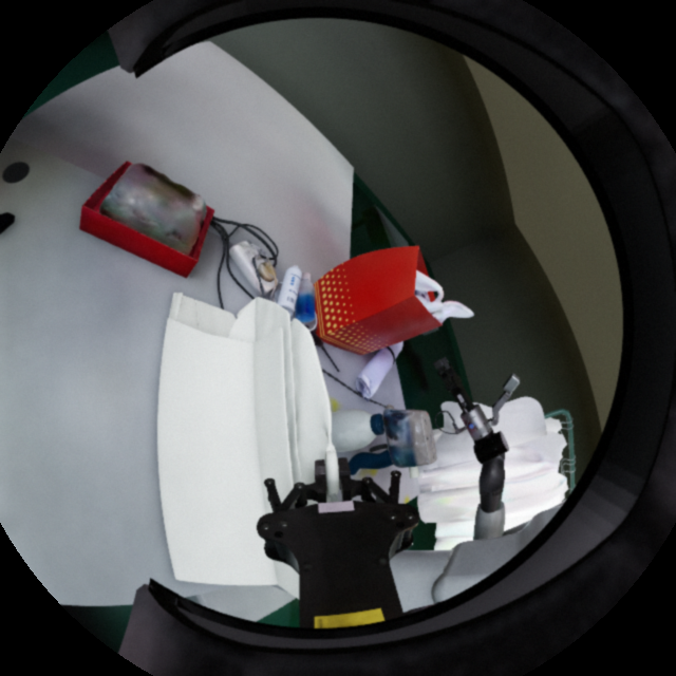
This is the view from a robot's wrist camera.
Question: In the actual world, the plastic bag at (153, 192) is how far from the red gift bag at (365, 314)?
(A) 94 cm (B) 46 cm
Answer: (B)

Question: Depth check: which is nearer the camera, the handheld appliance at (418, 440) or the white roll at (365, 388)?
(A) the white roll (B) the handheld appliance
Answer: (B)

Question: what is distance of the plastic bag at (153, 192) to the camera
(A) 82 cm (B) 18 cm (C) 49 cm (D) 30 cm
Answer: (D)

Question: Q: distance between the white bottle at (293, 285) and the white roll at (365, 388)?
(A) 33 cm (B) 47 cm
Answer: (A)

Question: Could you estimate how far the red gift bag at (365, 314) is from the camera?
(A) 55 cm (B) 227 cm (C) 112 cm (D) 458 cm
Answer: (A)

Question: Please determine whether point (168, 267) is closer to the camera than the white bottle at (293, 285).
(A) Yes (B) No
Answer: (A)

